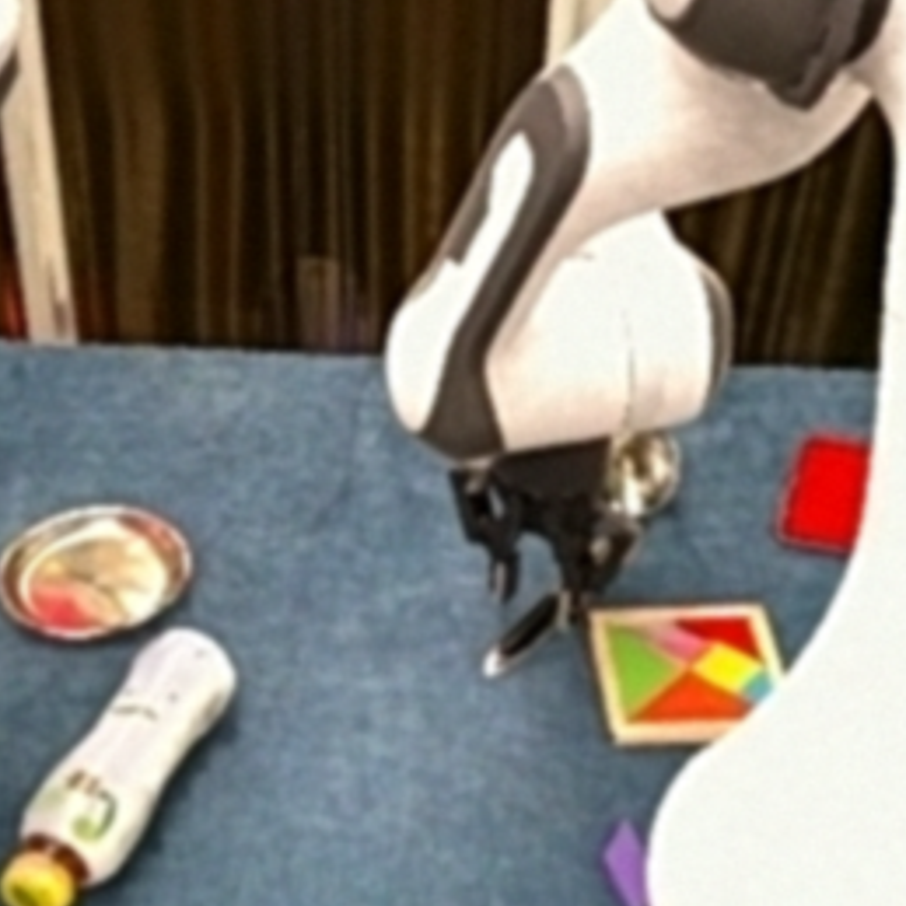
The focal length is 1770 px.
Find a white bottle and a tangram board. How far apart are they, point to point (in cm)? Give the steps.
White bottle: at (173, 708), depth: about 108.5 cm
Tangram board: at (652, 627), depth: about 120.3 cm
Gap across the image: about 31.9 cm
Depth gap = 120.3 - 108.5 = 11.8 cm
Straight-line distance = sqrt(gap across the image^2 + depth gap^2) = sqrt(31.9^2 + 11.8^2) = 34.0 cm
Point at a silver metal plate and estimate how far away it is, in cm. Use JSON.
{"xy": [99, 589], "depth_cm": 124.6}
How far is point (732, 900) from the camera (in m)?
0.565
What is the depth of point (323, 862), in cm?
105.8
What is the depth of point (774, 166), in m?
0.754
